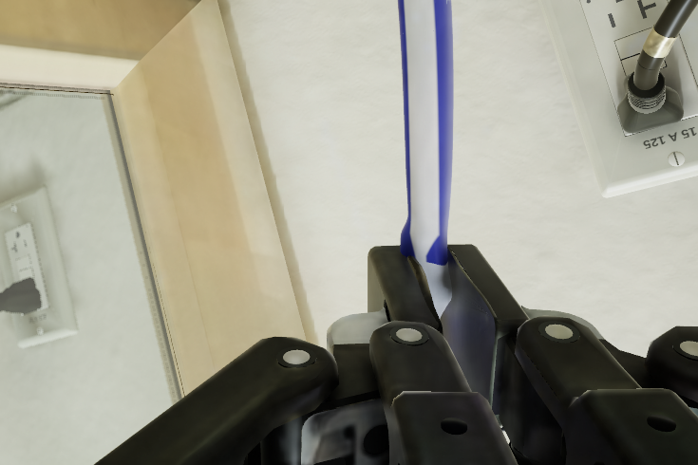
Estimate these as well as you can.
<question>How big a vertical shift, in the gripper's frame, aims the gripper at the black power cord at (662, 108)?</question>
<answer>0.4 cm up</answer>
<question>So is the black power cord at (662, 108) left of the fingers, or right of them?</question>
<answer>right</answer>
